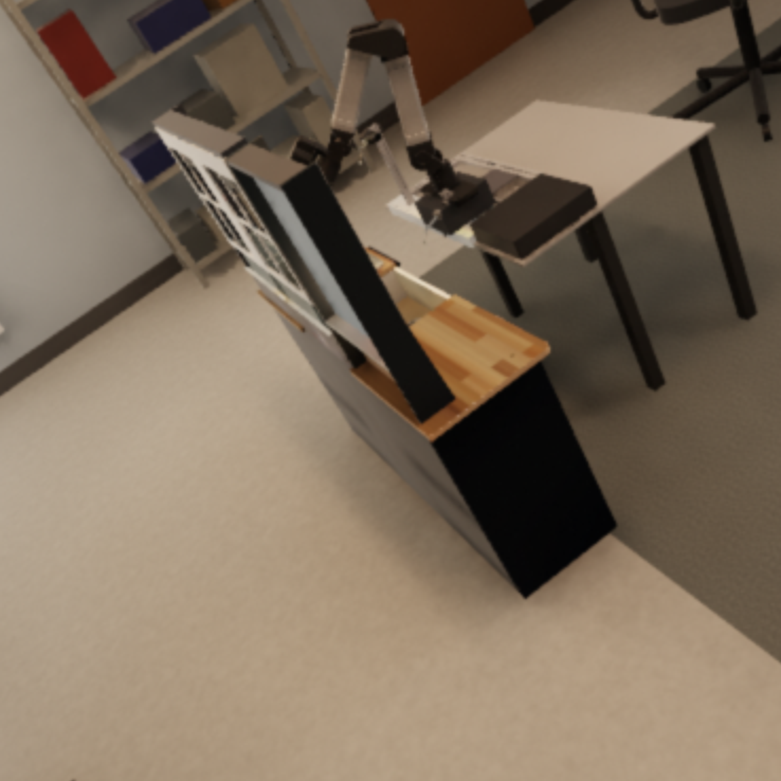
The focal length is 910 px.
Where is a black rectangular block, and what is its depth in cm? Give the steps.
Pixel: (540, 223)
Opposite edges: (489, 246), (579, 182)
Span in pixels = sqrt((579 - 489)^2 + (246 - 182)^2) = 110 px
Actual span: about 24.1 cm
Distance from the camera = focal length * actual span / span in pixels = 910 * 24.1 / 110 = 199.4 cm
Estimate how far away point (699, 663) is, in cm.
169.4
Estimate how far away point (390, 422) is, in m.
2.030
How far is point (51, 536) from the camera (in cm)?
323.2
